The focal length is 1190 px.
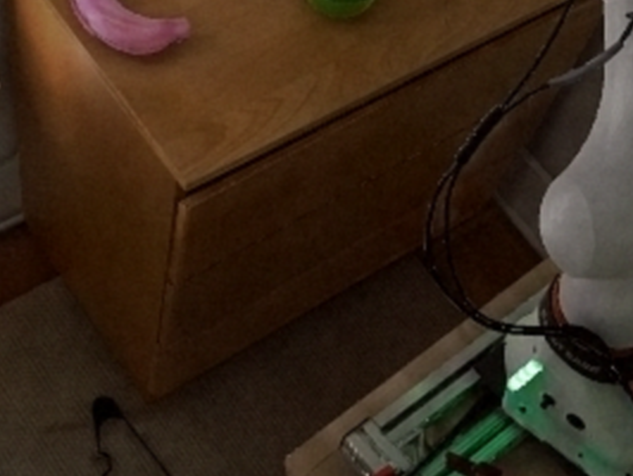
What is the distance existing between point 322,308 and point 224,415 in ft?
0.960

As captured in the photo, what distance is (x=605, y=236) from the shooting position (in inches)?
40.20

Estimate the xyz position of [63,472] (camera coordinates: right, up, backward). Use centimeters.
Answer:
(-43.6, -40.3, -206.7)

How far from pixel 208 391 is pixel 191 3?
0.816 meters

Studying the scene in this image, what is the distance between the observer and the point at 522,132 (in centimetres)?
214.7

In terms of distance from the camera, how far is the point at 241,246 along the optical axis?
1.743m

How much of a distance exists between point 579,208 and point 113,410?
4.254ft

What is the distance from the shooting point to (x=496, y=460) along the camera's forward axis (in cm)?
134.1

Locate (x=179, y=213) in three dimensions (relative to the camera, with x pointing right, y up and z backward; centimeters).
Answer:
(-17.8, 3.3, -155.1)

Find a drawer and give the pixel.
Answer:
(217, 293)

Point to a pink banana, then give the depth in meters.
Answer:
[155,34], 1.542 meters

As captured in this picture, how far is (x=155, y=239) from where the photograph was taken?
1685 millimetres

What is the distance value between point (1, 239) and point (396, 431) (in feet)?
3.994

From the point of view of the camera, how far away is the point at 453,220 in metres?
2.378

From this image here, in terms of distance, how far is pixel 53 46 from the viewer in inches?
65.78

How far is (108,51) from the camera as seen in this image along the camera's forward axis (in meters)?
1.569
